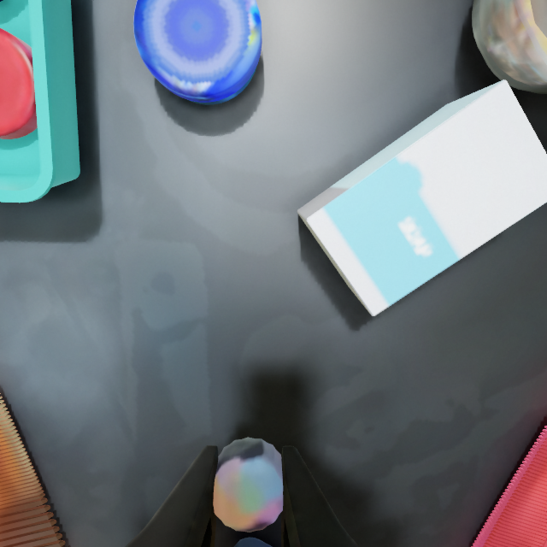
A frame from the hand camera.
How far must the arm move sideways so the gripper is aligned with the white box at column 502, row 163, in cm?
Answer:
7 cm right
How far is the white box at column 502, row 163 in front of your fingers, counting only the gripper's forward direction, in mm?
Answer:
About 46 mm
